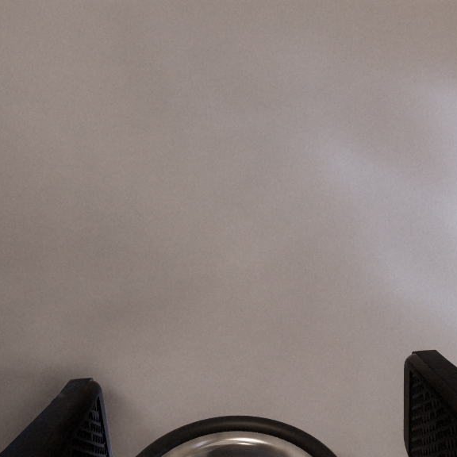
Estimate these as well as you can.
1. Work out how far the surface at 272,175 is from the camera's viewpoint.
0.125 meters
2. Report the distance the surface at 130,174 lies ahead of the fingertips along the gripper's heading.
0.006 meters
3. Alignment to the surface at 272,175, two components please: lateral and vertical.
0.004 meters to the right, then 0.041 meters up
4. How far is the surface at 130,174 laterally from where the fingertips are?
0.022 meters to the left
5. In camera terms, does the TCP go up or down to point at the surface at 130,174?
Up
